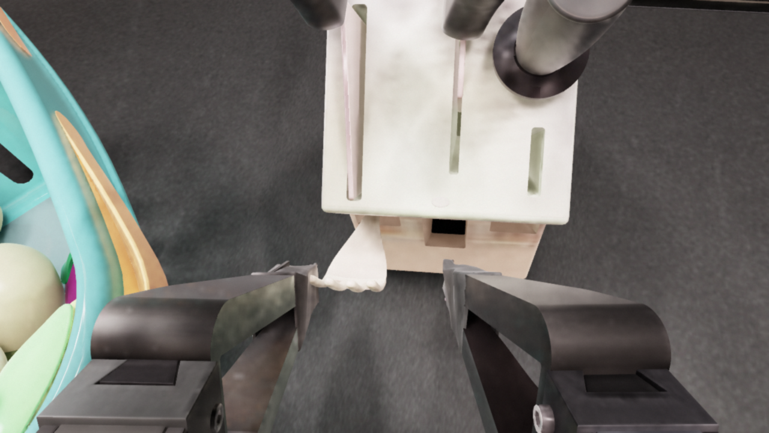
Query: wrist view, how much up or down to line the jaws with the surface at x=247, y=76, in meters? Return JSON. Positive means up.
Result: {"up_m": 0.046}
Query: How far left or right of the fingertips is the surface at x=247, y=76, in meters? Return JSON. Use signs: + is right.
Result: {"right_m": -0.086}
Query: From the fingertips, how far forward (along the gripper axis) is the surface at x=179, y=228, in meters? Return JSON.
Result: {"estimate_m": 0.106}
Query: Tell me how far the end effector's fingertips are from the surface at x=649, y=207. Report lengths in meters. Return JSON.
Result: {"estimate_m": 0.157}
